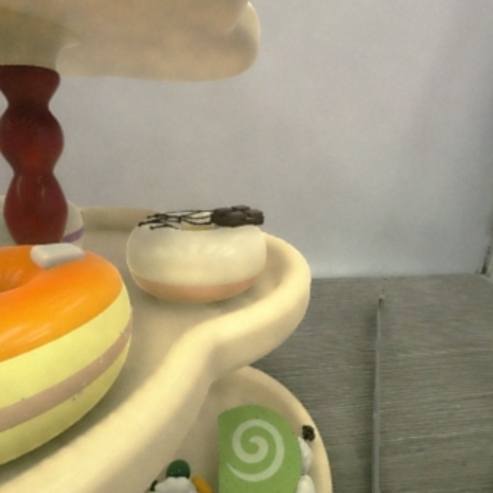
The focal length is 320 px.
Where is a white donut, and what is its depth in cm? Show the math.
Pixel: (208, 268)
Endpoints: (126, 263), (266, 249)
Size in pixels = √((266 − 126)² + (263 − 249)²) = 141 px
Real size ≈ 6.3 cm
Depth = focal length × real size / size in pixels = 320 × 6.3 / 141 = 14.3 cm
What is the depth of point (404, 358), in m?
0.30
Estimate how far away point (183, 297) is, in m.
0.14
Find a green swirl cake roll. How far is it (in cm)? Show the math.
Pixel: (247, 490)
Endpoints: (217, 481), (312, 481)
Size in pixels = 312 − 217 = 95 px
Real size ≈ 4.8 cm
Depth = focal length × real size / size in pixels = 320 × 4.8 / 95 = 16.2 cm
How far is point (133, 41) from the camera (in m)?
0.13
